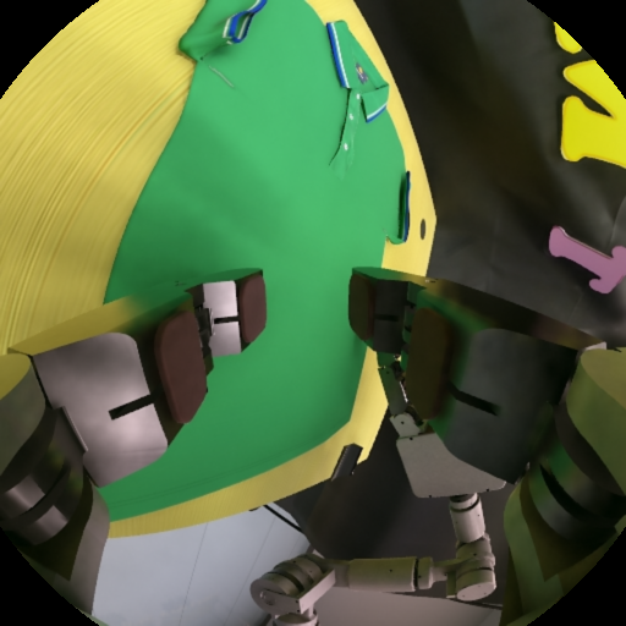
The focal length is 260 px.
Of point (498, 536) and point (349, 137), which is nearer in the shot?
point (349, 137)

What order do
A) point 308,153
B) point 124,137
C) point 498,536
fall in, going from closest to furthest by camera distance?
point 124,137 → point 308,153 → point 498,536

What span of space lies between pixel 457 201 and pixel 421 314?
77.1 cm

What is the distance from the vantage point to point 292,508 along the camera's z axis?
1.20m

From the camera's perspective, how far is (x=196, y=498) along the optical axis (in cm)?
19.0

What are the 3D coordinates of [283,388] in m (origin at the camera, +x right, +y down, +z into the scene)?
(-0.032, 0.080, 0.270)

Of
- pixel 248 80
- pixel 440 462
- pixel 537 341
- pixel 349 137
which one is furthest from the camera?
pixel 440 462

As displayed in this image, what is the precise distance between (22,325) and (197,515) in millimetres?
239

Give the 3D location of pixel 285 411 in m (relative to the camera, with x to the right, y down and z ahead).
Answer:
(-0.031, 0.112, 0.282)

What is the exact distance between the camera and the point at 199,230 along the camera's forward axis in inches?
6.32

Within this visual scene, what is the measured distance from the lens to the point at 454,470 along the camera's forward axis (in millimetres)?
291

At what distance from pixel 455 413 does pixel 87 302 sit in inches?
6.90

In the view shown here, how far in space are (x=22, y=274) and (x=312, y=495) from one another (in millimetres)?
1438

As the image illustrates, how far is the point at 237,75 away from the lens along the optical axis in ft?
0.46

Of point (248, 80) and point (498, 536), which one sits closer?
point (248, 80)

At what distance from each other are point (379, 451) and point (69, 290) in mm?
1118

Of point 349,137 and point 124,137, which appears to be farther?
point 349,137

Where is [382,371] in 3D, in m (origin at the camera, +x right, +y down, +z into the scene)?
(0.098, 0.082, 0.354)

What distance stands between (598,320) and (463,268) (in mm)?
607

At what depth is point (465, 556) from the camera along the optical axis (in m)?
0.24

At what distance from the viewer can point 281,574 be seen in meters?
0.28

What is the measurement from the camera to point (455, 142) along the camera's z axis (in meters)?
0.48

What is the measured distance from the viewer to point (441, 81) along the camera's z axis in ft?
1.17
